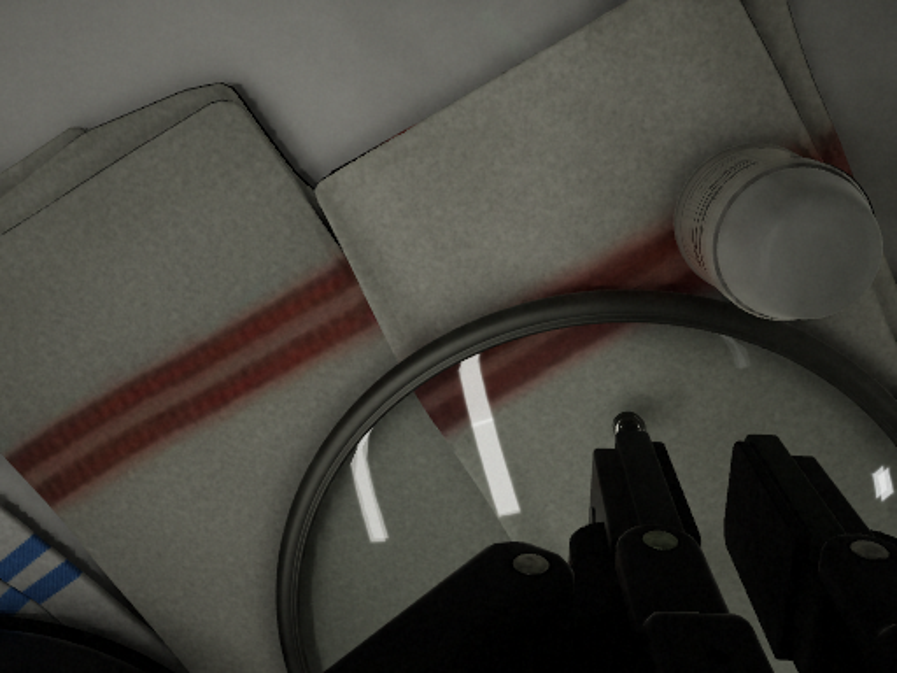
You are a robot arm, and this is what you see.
Along the approach direction, how far must the gripper still advance to reach the white container at pixel (696, 214), in meters?
0.101
Give the along-axis distance from the fingertip plane to the spot at pixel (34, 573). Give it in meters.
0.126
Do I correct left or right to get aligned with the white container at pixel (696, 214)?
right
